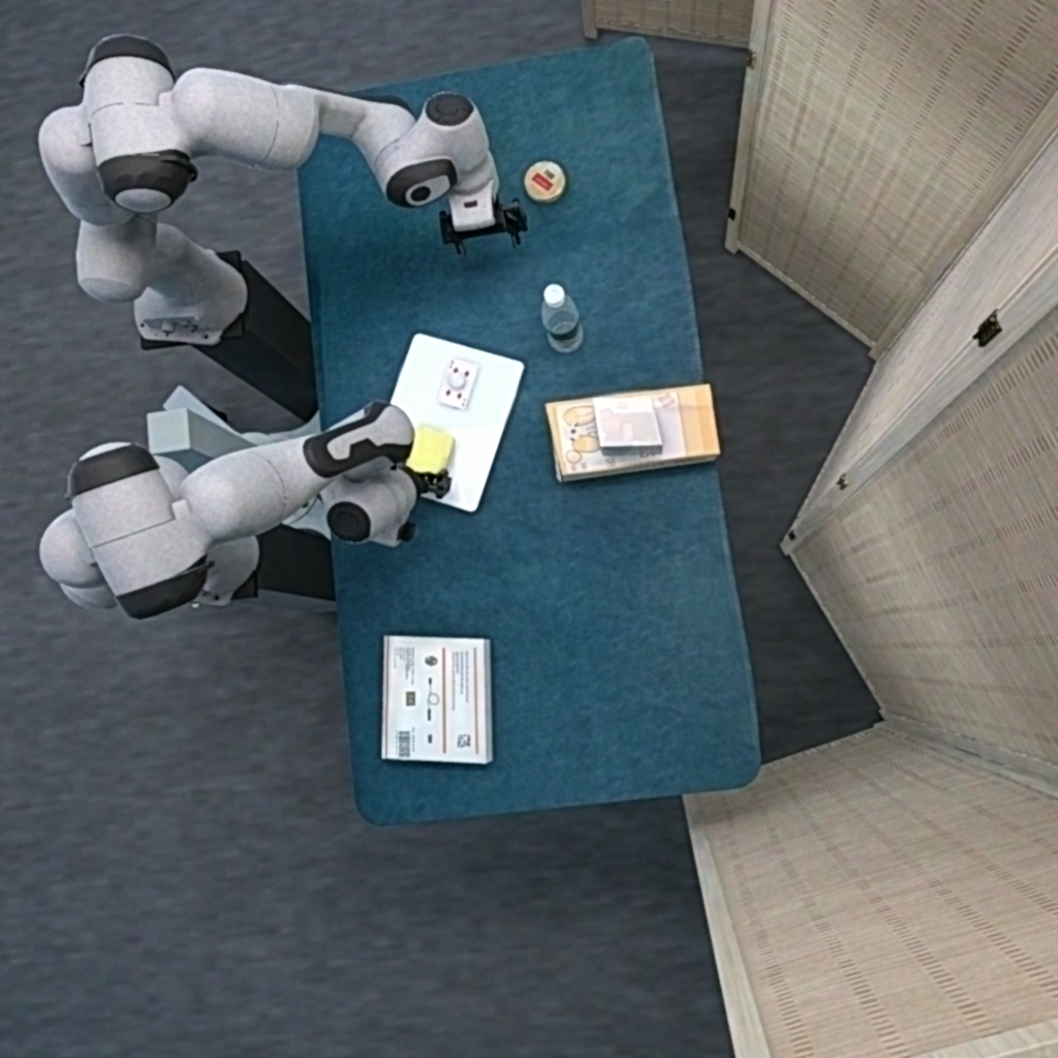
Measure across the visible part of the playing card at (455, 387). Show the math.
Actual size ≈ 8.5 cm
Endpoints: (450, 404), (465, 361)
Apparent size = √((465 − 450)² + (404 − 361)²) = 46 px
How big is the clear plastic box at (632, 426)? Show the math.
Actual size ≈ 9.9 cm
Endpoints: (597, 426), (658, 426)
Apparent size = 658 − 597 = 61 px
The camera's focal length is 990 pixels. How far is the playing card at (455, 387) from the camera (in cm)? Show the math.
Distance from the camera = focal length × actual size ÷ apparent size = 990 × 8.5 ÷ 46 = 182.9 cm
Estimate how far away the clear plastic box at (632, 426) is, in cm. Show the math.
Distance from the camera = focal length × actual size ÷ apparent size = 990 × 9.9 ÷ 61 = 160.7 cm
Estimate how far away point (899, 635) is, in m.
1.758
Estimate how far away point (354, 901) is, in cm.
244.6
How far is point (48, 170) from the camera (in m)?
1.326
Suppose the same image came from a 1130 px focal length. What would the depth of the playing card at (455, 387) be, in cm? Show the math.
Distance from the camera = focal length × actual size ÷ apparent size = 1130 × 8.5 ÷ 46 = 208.8 cm
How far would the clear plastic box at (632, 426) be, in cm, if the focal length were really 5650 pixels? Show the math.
Distance from the camera = focal length × actual size ÷ apparent size = 5650 × 9.9 ÷ 61 = 917.0 cm
